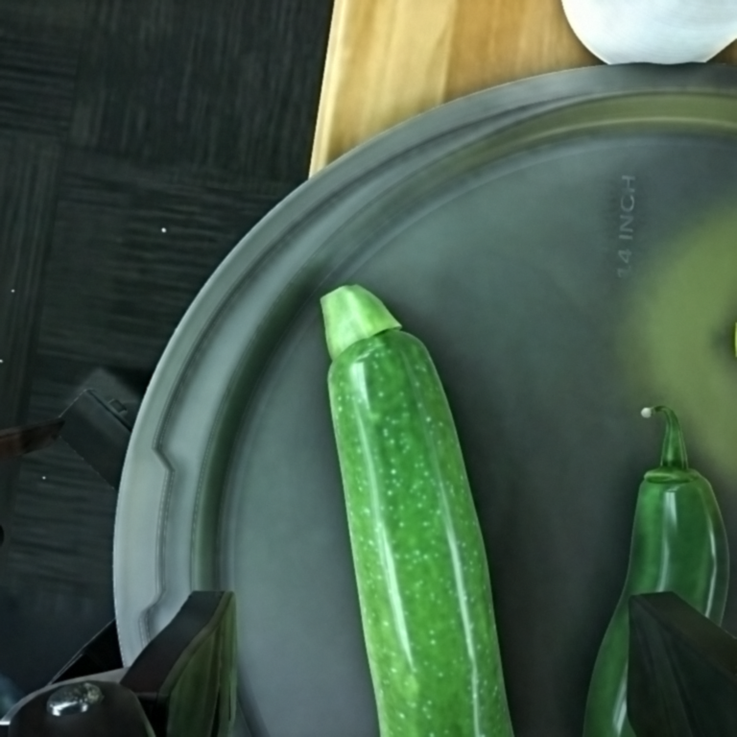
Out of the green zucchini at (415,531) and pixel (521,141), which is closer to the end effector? The green zucchini at (415,531).
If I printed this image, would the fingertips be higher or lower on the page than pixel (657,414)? Lower.
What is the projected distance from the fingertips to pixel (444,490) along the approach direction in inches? 3.3 inches.
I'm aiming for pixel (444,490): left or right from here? Right.
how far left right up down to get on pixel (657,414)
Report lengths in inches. 3.5 inches right, then 1.3 inches up.
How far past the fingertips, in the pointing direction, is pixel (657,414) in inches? 4.6 inches.
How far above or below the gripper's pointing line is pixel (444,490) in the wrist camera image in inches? 0.5 inches up.
